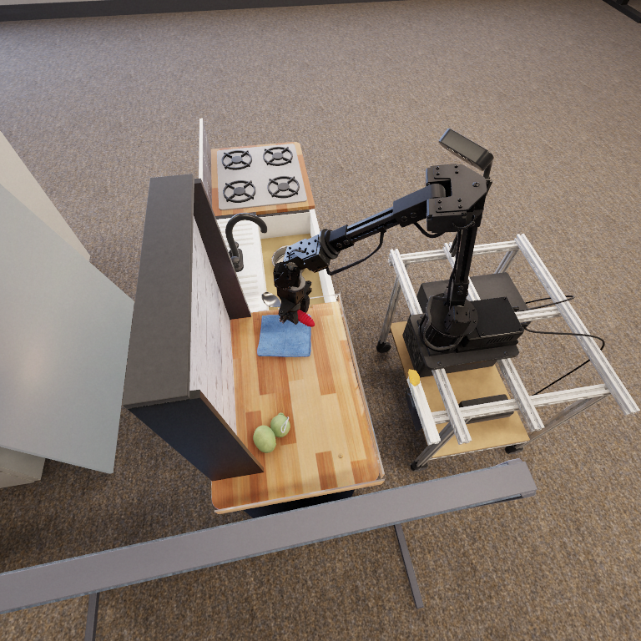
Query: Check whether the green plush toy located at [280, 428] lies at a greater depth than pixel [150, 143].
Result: nope
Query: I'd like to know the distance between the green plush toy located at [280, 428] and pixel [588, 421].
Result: 1.13 metres
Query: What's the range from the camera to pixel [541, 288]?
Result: 1.57 metres
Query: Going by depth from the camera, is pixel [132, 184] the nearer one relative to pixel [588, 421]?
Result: nope
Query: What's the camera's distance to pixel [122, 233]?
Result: 1.72 metres
